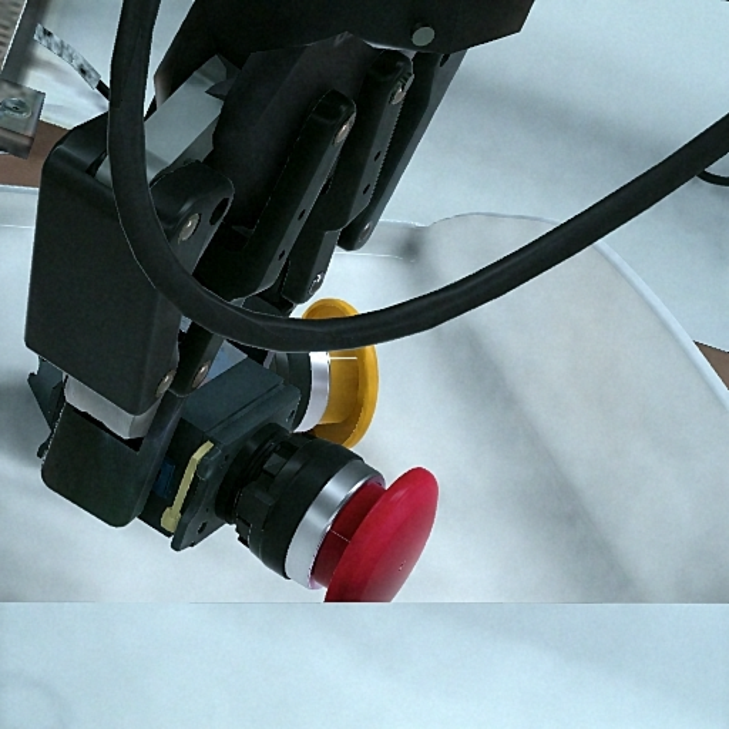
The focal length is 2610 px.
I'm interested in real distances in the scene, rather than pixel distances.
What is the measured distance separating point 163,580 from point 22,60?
0.656 m

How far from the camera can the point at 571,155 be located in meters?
1.341

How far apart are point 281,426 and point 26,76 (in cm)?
69.5

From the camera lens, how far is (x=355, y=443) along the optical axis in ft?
2.129

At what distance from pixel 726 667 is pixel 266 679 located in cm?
10.9

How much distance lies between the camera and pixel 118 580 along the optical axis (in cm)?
59.3

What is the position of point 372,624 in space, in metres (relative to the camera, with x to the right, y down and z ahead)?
(0.001, 0.049, 0.492)

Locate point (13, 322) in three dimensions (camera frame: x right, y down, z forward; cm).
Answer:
(-8.8, -1.1, 65.6)

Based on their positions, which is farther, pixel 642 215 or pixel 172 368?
pixel 642 215

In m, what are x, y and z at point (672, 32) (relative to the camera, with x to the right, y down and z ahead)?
(0.177, -0.191, 1.503)

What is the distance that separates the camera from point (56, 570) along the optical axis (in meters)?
0.588

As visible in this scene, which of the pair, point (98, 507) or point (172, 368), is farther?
point (98, 507)

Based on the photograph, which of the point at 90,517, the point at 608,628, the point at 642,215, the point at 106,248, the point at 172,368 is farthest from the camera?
the point at 642,215

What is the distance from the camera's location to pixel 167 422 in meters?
0.518

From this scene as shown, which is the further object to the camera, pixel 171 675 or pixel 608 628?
pixel 608 628

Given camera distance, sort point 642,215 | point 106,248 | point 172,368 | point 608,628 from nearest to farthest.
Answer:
point 106,248
point 172,368
point 608,628
point 642,215

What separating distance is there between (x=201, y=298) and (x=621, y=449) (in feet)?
0.935

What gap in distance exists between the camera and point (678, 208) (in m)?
1.339

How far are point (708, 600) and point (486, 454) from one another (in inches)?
3.24

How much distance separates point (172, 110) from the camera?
46.1cm

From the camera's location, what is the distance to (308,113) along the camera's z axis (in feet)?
1.590

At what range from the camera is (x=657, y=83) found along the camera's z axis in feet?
4.736

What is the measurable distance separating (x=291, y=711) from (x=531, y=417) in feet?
0.827
